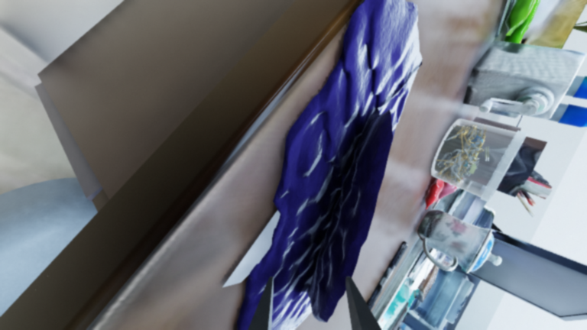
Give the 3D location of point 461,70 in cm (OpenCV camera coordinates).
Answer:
(18.5, -10.4, 28.2)

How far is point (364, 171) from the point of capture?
125 mm

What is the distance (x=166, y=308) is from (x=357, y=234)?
0.09 m

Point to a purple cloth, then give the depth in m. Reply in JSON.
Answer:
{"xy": [318, 220], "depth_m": 0.163}

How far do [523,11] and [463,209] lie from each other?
388 millimetres

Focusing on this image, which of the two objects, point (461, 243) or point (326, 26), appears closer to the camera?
point (326, 26)

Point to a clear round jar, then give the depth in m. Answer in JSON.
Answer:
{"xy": [476, 163], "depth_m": 0.317}

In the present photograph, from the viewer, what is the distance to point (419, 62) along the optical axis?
0.18 m

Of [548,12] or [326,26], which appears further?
[548,12]

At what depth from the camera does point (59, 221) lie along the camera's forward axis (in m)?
0.52

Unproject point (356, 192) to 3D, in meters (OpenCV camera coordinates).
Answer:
(0.032, 0.014, 0.131)

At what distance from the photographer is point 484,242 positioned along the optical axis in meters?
0.42

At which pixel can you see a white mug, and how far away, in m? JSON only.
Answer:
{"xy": [442, 237], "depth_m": 0.455}

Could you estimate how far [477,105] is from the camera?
1.104ft

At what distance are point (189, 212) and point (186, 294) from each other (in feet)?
0.14

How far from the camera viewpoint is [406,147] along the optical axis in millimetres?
253

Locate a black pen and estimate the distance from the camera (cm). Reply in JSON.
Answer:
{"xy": [389, 273], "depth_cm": 42.5}

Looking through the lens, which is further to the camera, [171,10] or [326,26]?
[171,10]

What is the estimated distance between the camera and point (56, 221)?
51.5 cm

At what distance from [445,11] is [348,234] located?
18.5cm

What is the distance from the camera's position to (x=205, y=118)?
0.12 m

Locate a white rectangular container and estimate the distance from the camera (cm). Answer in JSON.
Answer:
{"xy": [549, 79], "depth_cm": 27.0}
